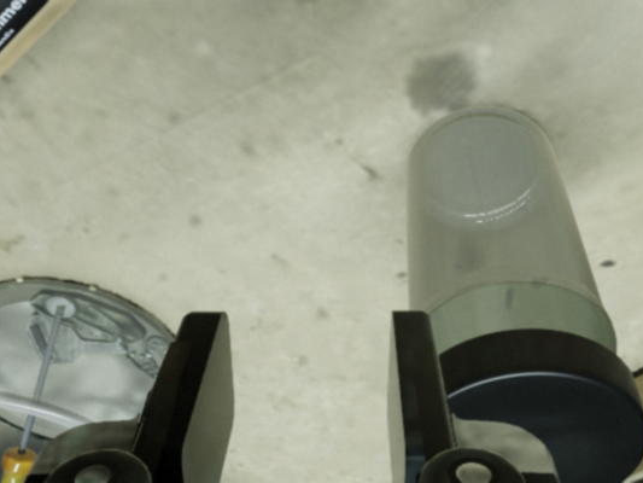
Question: distance camera the surface at <159, 180>
Measure in mm. Answer in JSON.
Answer: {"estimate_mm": 253}

Question: what's the real distance the surface at <597, 365> to the surface at <357, 400>
Measure in mm. Answer in JSON.
Answer: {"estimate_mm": 180}

Question: Which sits closer to the camera, the surface at <252, 109> or the surface at <597, 365>, in this frame? Answer in JSON.
Answer: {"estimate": "surface at <597, 365>"}

Question: Distance of the surface at <403, 372> from camera < 50 millimetres? Answer in JSON.
Answer: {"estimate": false}

Question: Determine whether the surface at <139, 71> is positioned farther from the camera than the surface at <357, 400>. Answer in JSON.
Answer: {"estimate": false}

Question: please estimate depth for the surface at <397, 46>
Measure in mm. Answer in JSON.
Answer: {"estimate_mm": 218}

